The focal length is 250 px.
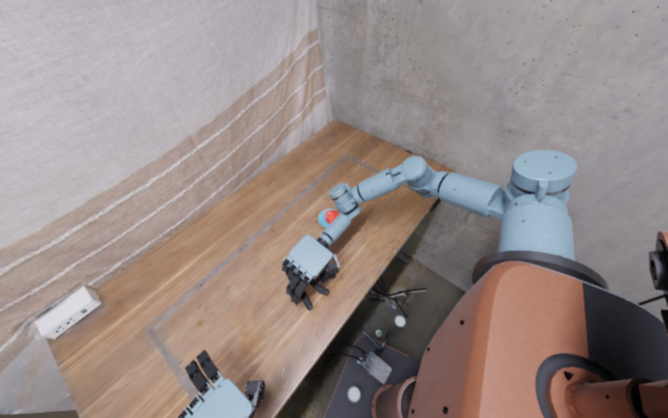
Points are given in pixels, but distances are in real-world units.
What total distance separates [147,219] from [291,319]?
0.61 m

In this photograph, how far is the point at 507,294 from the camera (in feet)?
0.96

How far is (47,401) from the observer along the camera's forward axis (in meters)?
0.92

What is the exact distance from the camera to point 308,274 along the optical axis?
0.71m

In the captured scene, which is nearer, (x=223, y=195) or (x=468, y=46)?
(x=468, y=46)

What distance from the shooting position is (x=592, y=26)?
2.176 ft

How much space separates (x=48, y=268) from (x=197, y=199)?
0.45 m

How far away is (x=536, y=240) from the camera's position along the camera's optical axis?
0.40 metres

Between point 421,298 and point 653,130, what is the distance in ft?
4.32

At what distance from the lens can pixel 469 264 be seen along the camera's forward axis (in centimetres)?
151.5

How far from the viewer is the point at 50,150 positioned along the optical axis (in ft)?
1.98

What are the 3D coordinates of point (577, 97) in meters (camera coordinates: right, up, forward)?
(0.740, 0.337, 0.765)

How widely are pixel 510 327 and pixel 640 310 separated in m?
0.15

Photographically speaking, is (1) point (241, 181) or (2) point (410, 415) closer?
(2) point (410, 415)

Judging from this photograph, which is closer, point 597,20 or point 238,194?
point 597,20

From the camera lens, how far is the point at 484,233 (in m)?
1.30

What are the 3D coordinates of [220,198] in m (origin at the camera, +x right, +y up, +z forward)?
(-0.501, 0.048, 1.112)
